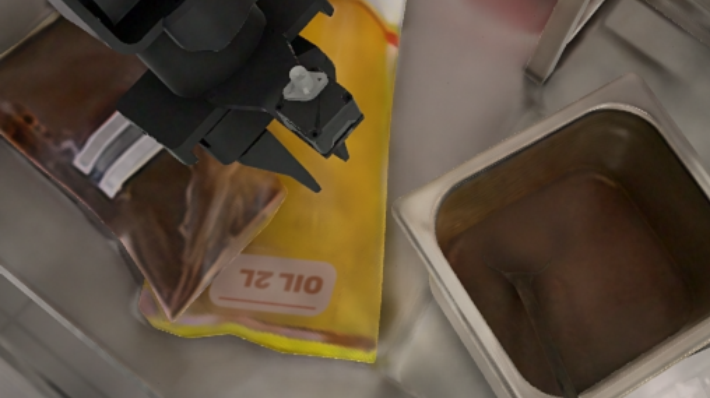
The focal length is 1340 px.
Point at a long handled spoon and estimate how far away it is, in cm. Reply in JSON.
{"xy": [519, 279], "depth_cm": 81.2}
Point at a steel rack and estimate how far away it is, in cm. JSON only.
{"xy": [573, 6], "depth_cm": 79.9}
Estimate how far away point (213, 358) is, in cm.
80.5
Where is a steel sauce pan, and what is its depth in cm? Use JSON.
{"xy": [618, 238], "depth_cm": 83.6}
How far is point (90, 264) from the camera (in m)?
0.817
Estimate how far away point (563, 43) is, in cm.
84.9
